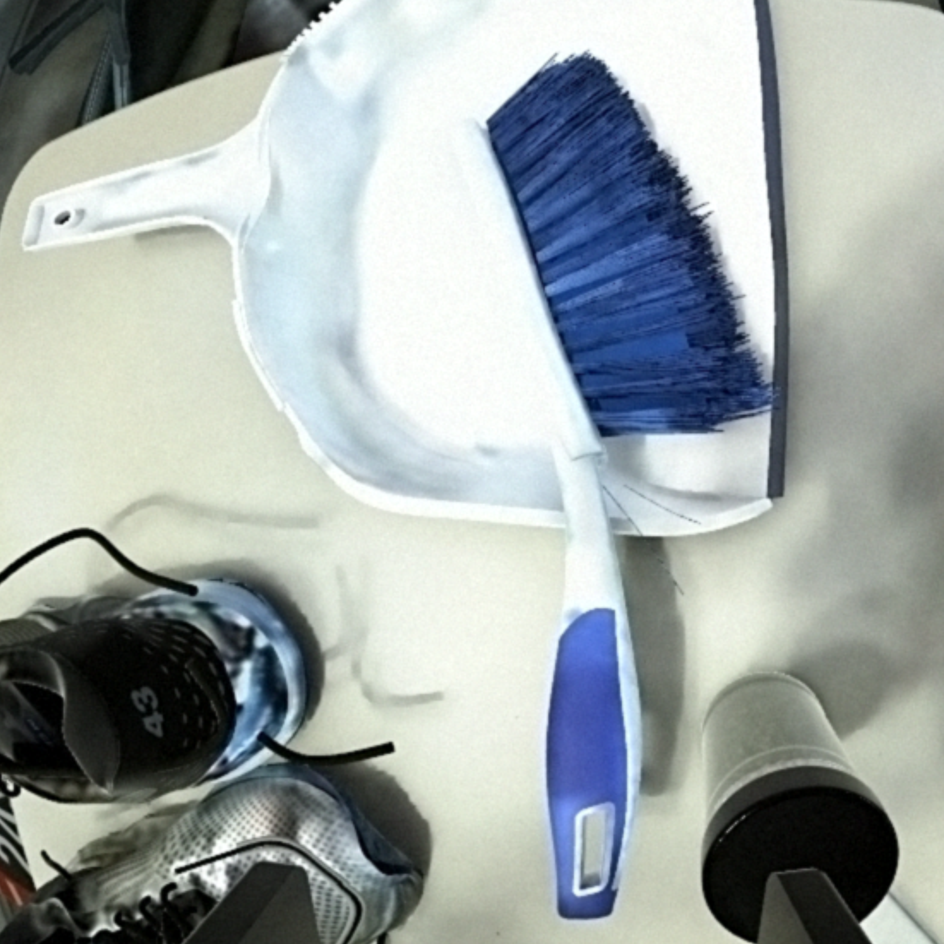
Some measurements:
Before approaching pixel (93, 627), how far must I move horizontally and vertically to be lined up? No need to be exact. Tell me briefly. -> 0.18m left and 0.00m up to line up with pixel (93, 627).
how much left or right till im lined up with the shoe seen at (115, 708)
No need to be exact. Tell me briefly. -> Best guess: 0.14m left.
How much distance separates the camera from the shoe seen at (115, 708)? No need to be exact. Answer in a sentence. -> It's 0.17m away.
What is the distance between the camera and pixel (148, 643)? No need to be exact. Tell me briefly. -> 0.20m, roughly.
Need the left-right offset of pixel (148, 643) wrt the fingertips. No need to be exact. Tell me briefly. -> Roughly 0.15m left.
